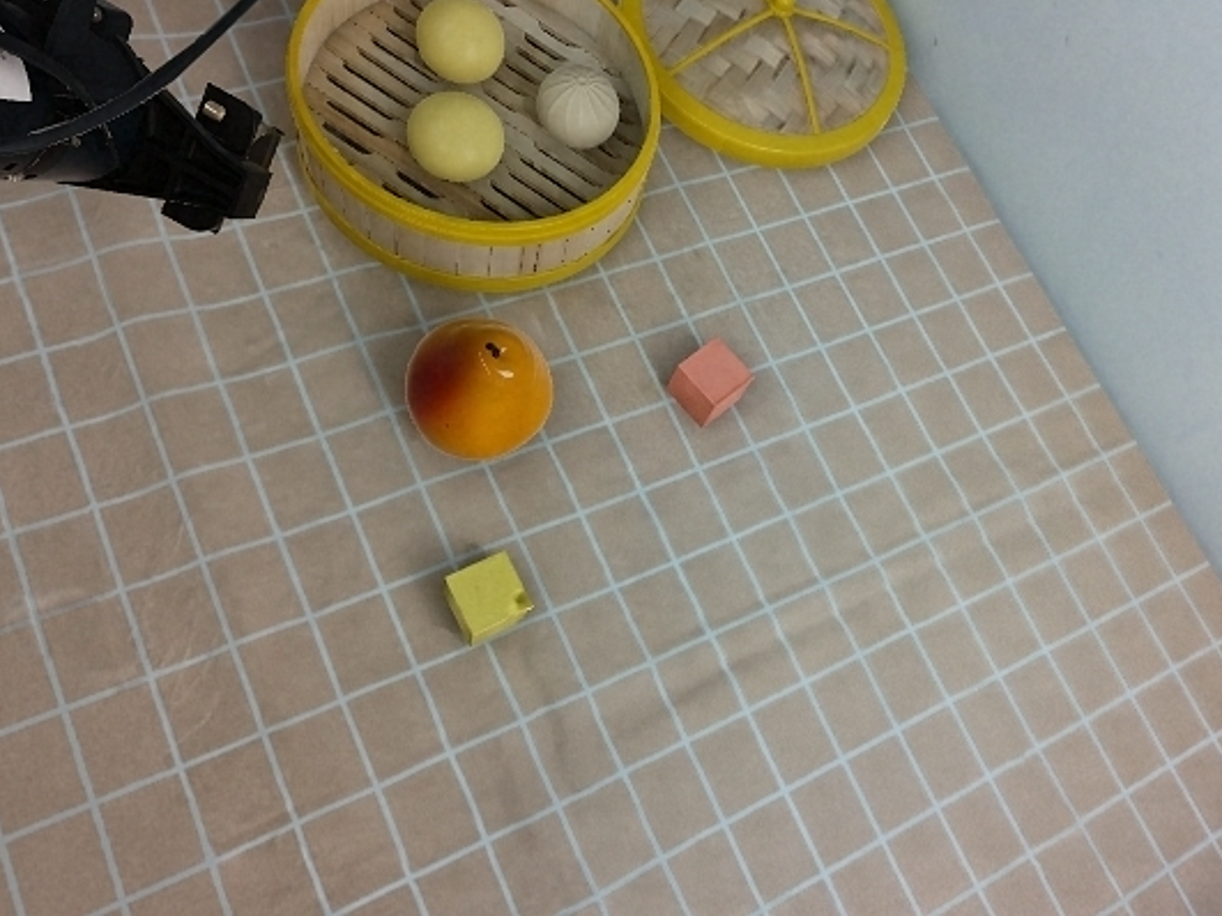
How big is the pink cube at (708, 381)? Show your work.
Real size ≈ 4.7 cm
Edge pixels: (681, 407), (736, 356)
Size in pixels = √((736 - 681)² + (407 - 356)²) = 75 px
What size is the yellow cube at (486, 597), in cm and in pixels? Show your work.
Real size ≈ 4.1 cm
Edge pixels: (453, 614), (519, 581)
Size in pixels = √((519 - 453)² + (614 - 581)²) = 74 px
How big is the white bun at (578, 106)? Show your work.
Real size ≈ 5.2 cm
Edge pixels: (548, 76), (609, 137)
Size in pixels = √((609 - 548)² + (137 - 76)²) = 86 px
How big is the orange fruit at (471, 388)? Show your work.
Real size ≈ 7.8 cm
Edge pixels: (405, 388), (551, 388)
Size in pixels = 551 - 405 = 146 px
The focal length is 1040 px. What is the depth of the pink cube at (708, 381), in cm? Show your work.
Depth = focal length · real size / size in pixels = 1040 · 4.7 / 75 = 65.2 cm
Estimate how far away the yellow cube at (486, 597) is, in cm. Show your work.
Depth = focal length · real size / size in pixels = 1040 · 4.1 / 74 = 57.6 cm
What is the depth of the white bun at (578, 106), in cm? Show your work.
Depth = focal length · real size / size in pixels = 1040 · 5.2 / 86 = 62.9 cm
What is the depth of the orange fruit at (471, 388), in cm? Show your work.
Depth = focal length · real size / size in pixels = 1040 · 7.8 / 146 = 55.6 cm
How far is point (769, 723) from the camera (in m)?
0.589
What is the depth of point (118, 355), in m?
0.568
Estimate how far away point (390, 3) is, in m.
0.673
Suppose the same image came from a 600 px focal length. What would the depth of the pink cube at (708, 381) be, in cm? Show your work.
Depth = focal length · real size / size in pixels = 600 · 4.7 / 75 = 37.6 cm
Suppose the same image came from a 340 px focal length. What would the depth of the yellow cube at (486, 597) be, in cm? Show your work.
Depth = focal length · real size / size in pixels = 340 · 4.1 / 74 = 18.8 cm
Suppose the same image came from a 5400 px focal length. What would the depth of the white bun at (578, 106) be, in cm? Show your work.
Depth = focal length · real size / size in pixels = 5400 · 5.2 / 86 = 326.5 cm
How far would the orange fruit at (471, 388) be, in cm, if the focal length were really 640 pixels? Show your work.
Depth = focal length · real size / size in pixels = 640 · 7.8 / 146 = 34.2 cm
